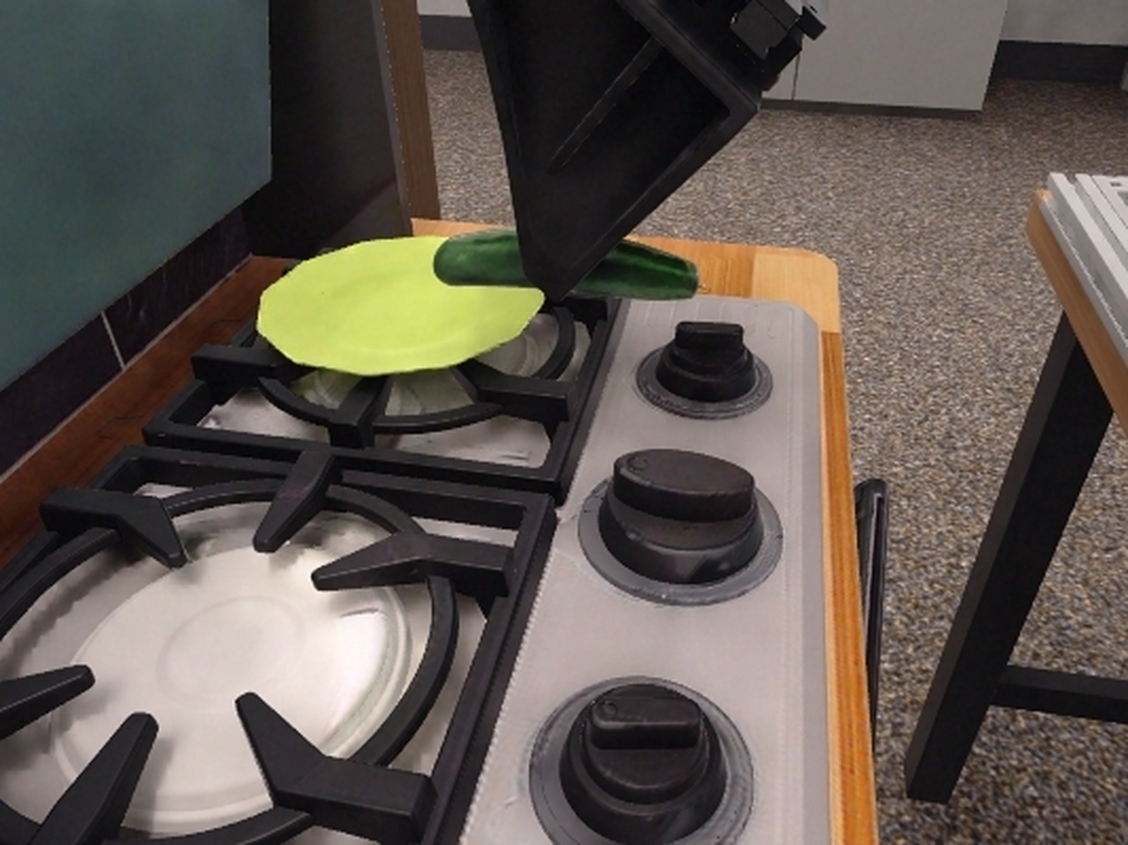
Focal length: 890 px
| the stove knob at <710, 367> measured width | 3 cm |
